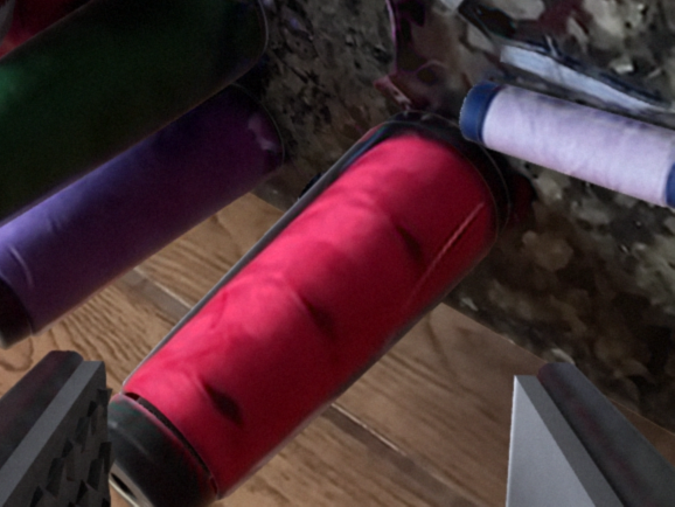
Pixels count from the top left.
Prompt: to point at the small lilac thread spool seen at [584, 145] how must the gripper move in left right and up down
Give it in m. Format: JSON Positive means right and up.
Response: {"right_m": 0.061, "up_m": 0.022}

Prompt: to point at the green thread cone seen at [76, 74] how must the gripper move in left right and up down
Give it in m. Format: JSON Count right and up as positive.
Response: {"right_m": -0.065, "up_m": 0.036}

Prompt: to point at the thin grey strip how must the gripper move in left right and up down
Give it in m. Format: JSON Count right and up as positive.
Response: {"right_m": 0.054, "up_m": 0.038}

